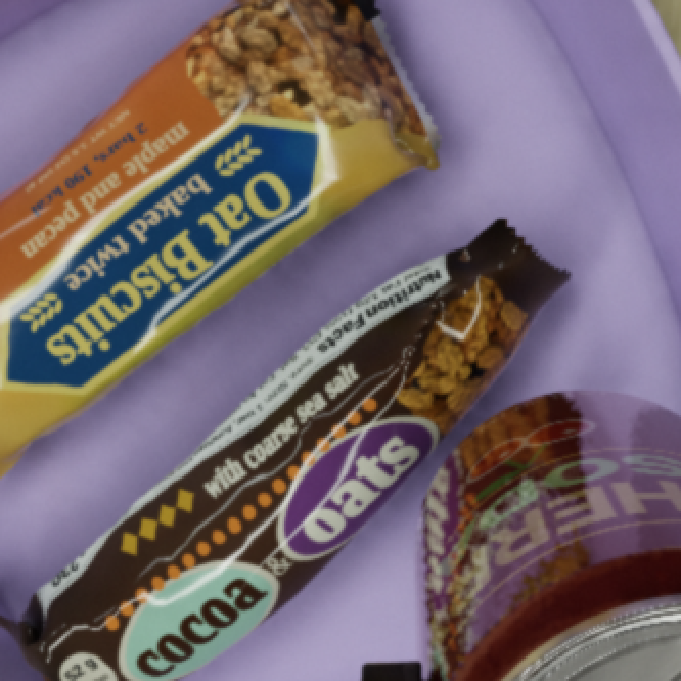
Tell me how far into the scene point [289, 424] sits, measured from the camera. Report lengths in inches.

9.9 inches

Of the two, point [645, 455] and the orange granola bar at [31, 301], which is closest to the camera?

point [645, 455]

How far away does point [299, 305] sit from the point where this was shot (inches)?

10.8 inches

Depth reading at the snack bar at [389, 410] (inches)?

9.6 inches

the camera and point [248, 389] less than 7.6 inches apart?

no

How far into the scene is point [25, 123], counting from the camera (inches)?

10.8 inches

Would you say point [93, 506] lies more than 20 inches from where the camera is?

no

